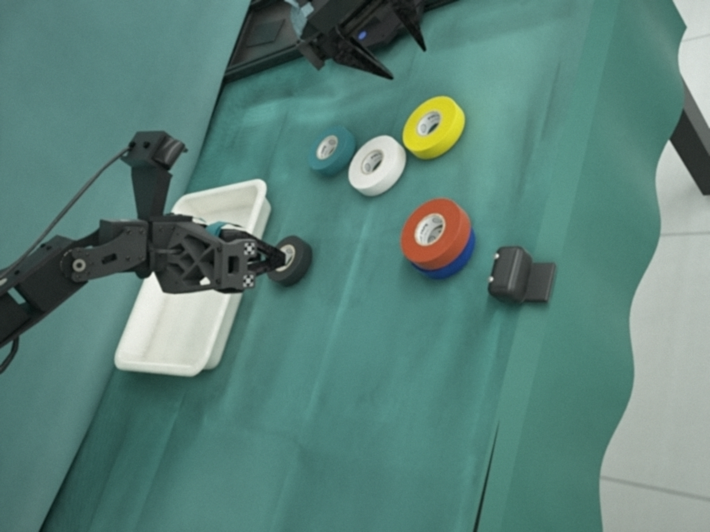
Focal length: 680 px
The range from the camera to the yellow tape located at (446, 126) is 79.5 cm.
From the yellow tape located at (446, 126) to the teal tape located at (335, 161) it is 17.8 cm.
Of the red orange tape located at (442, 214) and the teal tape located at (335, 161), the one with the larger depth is the teal tape.
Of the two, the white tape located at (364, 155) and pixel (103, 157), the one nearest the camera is the white tape located at (364, 155).
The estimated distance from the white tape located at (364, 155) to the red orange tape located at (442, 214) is 20.4 cm.
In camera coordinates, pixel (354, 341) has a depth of 77.0 cm.
